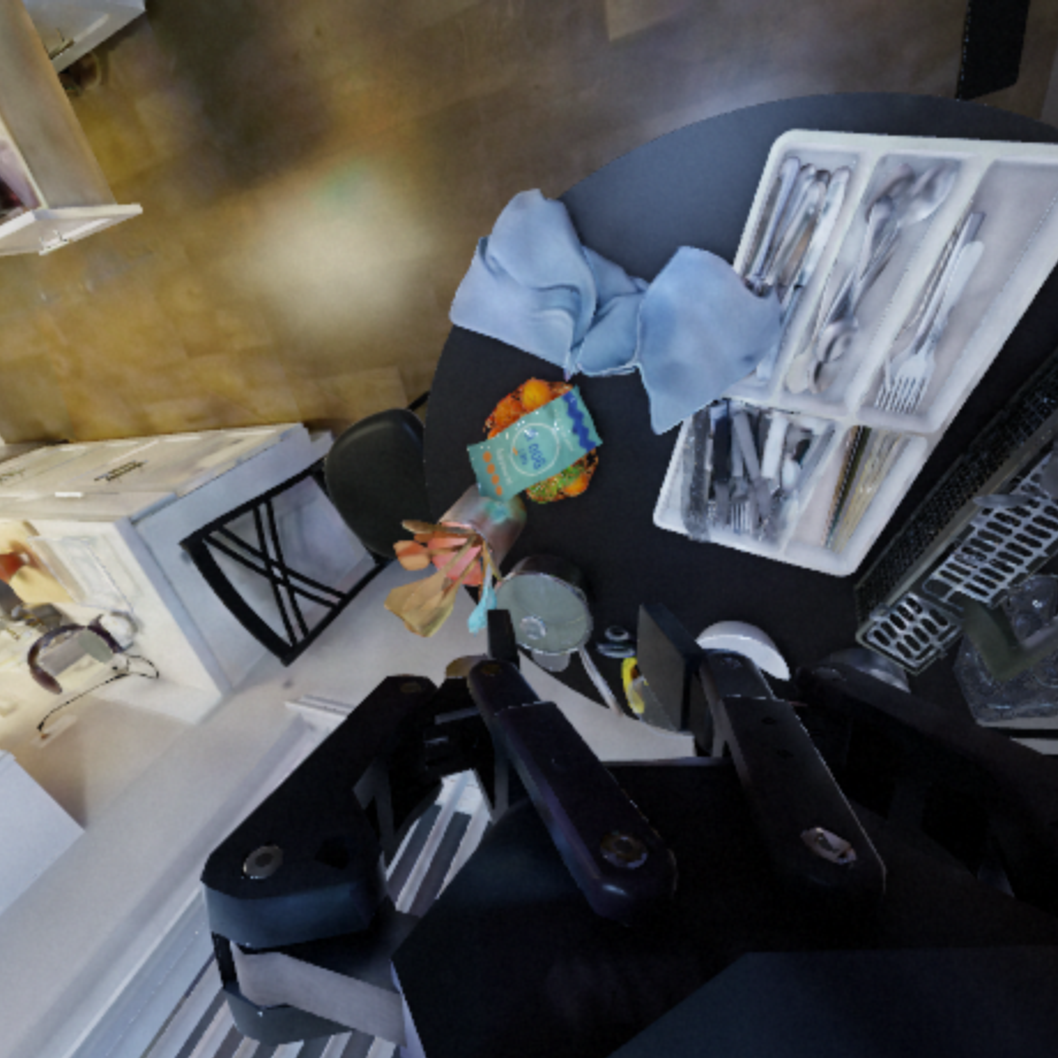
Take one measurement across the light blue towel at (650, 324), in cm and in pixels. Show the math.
True size ≈ 40.5 cm
Edge pixels: (487, 236), (745, 376)
Size in the image = √((745 − 487)² + (376 − 236)²) = 294 px
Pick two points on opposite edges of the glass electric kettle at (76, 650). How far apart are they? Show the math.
True size ≈ 18.2 cm
Edge pixels: (57, 625), (94, 674)
Size in the image = √((94 − 57)² + (674 − 625)²) = 61 px
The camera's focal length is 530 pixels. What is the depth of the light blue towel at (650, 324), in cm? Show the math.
Depth = focal length × true size ÷ size in the image = 530 × 40.5 ÷ 294 = 73.0 cm
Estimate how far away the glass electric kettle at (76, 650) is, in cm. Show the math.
Depth = focal length × true size ÷ size in the image = 530 × 18.2 ÷ 61 = 158.1 cm
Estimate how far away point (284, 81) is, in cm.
144.9
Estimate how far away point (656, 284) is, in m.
0.687
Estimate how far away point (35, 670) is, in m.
1.545
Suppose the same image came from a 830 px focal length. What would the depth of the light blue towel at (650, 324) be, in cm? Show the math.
Depth = focal length × true size ÷ size in the image = 830 × 40.5 ÷ 294 = 114.3 cm
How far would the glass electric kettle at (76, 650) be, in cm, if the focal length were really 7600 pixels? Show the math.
Depth = focal length × true size ÷ size in the image = 7600 × 18.2 ÷ 61 = 2267.5 cm
